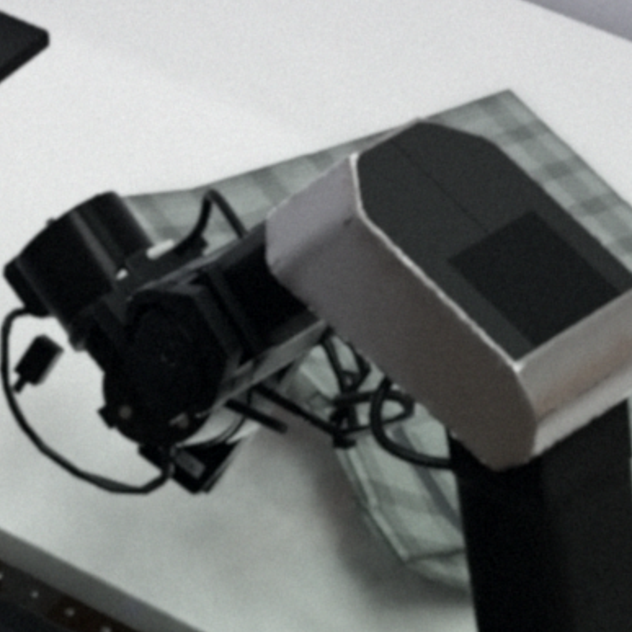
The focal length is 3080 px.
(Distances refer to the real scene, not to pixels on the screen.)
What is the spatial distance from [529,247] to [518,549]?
0.126m

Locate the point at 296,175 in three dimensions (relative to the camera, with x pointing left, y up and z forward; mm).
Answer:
(12, 84, 1850)

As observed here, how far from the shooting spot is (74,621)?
2597 mm

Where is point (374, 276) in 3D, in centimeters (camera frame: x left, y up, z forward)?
(-2.4, 1.6, 123.4)

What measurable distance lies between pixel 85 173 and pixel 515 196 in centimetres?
64.8

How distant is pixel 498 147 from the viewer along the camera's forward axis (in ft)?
4.152

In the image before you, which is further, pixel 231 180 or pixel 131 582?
pixel 231 180

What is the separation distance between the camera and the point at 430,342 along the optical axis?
1.225 meters

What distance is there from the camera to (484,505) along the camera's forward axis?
126.6cm

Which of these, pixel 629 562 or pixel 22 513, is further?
pixel 22 513

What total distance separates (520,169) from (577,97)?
2.197 feet

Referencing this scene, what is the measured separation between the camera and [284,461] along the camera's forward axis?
5.464 feet

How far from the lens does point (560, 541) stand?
4.099ft

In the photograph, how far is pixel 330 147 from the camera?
187.2 cm

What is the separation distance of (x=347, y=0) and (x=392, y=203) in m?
0.784

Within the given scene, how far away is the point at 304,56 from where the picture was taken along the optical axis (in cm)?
195.3

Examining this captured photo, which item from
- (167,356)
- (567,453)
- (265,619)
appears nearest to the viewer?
(567,453)

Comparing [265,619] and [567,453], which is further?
[265,619]

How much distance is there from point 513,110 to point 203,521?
0.404 metres

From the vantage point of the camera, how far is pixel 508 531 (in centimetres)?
126.1

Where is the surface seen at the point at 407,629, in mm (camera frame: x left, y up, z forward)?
(-47, -160, 1570)

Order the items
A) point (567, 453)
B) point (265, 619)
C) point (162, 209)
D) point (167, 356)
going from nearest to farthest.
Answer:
point (567, 453) → point (167, 356) → point (265, 619) → point (162, 209)

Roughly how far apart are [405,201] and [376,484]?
1.208 ft
